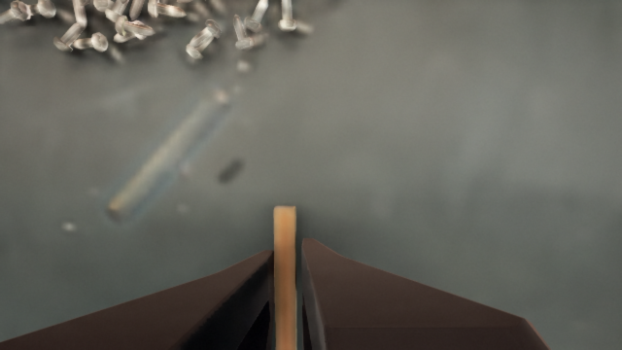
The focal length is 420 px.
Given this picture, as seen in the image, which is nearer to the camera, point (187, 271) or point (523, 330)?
point (523, 330)

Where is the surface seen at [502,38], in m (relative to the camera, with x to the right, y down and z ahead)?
(0.047, -0.034, 0.103)

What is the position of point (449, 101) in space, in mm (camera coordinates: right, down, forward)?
(35, -19, 105)

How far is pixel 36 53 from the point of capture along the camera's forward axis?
10.6 centimetres

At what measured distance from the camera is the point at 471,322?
3.6 centimetres

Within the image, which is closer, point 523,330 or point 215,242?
point 523,330

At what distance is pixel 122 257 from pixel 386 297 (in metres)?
0.091

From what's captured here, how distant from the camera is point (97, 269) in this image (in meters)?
0.114

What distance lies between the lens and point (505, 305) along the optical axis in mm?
112

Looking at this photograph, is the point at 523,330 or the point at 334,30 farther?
the point at 334,30

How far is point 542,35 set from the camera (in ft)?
0.336

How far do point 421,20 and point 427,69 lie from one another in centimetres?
1.2

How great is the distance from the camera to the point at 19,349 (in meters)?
0.038

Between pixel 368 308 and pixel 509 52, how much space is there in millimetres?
88

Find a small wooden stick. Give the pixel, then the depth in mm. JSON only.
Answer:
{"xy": [289, 237], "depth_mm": 108}

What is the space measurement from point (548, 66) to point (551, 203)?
0.035 metres

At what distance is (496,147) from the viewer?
0.107 m

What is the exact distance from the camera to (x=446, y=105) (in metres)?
0.105
